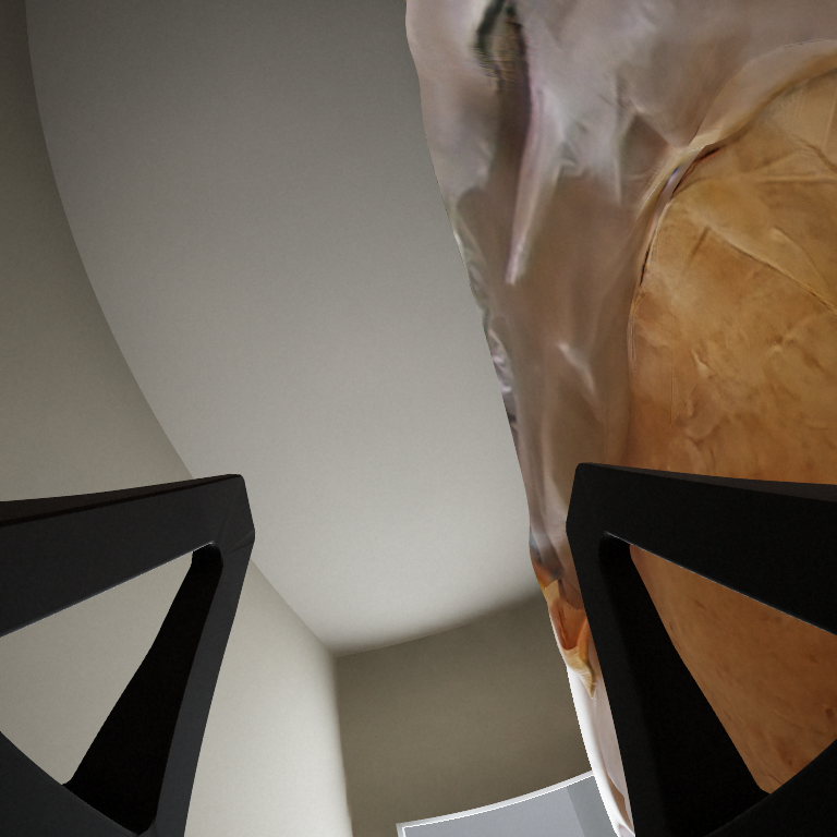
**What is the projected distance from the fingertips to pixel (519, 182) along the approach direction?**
~8.3 inches

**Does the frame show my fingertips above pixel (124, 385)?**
no

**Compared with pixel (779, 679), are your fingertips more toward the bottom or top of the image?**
top

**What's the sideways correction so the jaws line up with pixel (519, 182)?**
2.7 inches to the right

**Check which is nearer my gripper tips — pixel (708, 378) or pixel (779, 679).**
pixel (708, 378)

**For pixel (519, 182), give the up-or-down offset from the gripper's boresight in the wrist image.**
4.2 inches up

